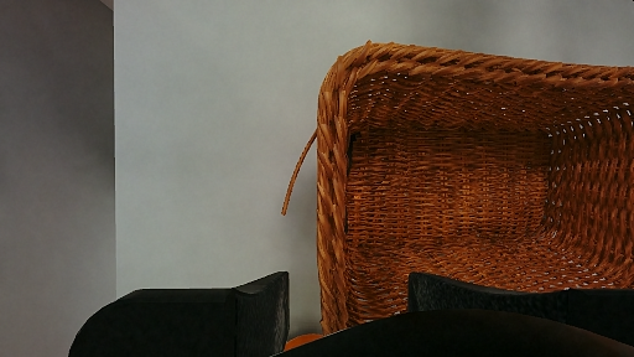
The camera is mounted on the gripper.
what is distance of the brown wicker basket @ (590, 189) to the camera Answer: 236mm
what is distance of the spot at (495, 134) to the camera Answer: 241mm
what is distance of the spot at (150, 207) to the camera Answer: 197mm
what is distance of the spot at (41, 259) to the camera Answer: 263mm
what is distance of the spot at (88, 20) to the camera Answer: 455mm
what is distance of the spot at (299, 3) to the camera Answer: 197mm
